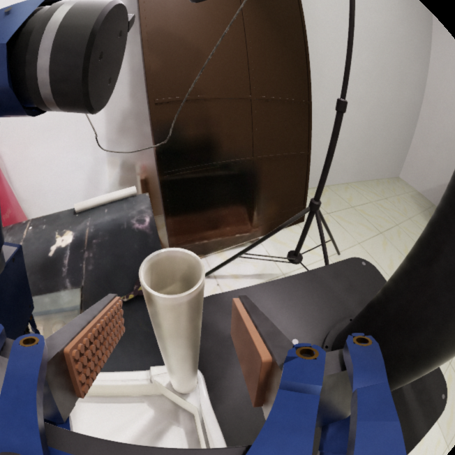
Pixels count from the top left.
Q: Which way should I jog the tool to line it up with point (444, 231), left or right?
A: right
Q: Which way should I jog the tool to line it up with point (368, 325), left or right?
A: right
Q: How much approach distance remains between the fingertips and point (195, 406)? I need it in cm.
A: about 6 centimetres
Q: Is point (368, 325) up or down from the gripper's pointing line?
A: down
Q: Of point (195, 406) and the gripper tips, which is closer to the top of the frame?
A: the gripper tips
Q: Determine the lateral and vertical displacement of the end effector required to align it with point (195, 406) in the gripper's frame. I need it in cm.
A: right 1 centimetre; down 13 centimetres
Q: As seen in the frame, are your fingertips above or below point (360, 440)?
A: above
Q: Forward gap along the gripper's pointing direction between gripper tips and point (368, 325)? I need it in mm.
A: about 116 millimetres
